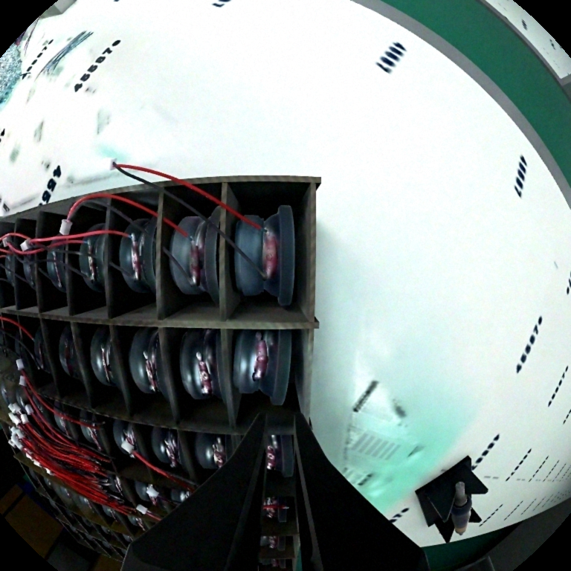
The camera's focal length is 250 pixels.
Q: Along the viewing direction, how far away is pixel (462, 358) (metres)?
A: 0.186
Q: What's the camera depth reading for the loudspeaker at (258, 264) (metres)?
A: 0.116
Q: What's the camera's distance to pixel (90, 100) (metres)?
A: 0.142
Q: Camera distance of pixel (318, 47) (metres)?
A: 0.150
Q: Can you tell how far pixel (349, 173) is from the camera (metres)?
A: 0.164
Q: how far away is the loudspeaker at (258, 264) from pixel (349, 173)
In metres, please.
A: 0.104
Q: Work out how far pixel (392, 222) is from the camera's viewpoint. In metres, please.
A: 0.170
